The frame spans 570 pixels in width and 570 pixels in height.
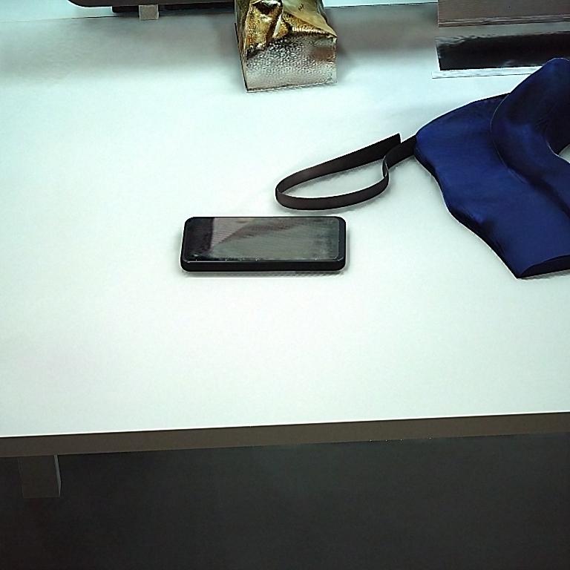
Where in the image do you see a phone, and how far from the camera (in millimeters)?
(277, 237), 2045 millimeters

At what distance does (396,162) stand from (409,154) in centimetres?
1.8

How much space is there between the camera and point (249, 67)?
7.411 ft

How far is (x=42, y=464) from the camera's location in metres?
2.805

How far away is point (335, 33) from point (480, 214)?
1.043 feet

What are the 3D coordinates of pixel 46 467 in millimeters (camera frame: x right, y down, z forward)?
(-323, 247, 2808)

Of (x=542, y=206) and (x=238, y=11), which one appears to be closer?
(x=542, y=206)

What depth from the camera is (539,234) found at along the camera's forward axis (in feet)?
6.663

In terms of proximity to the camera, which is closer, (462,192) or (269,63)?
(462,192)

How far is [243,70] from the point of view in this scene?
90.28 inches

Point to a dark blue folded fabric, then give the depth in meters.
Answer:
(504, 170), 2.113 meters

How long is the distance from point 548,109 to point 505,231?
0.568ft

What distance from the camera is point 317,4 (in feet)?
7.635

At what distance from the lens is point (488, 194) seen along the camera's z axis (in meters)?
2.082

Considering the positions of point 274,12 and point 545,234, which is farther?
point 274,12

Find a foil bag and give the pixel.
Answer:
[282,27]

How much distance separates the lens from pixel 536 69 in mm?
2285

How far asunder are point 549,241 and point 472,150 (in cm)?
17.0

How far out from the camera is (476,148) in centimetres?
214.7

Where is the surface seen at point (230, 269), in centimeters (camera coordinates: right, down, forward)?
(-5.3, -1.5, 202.1)
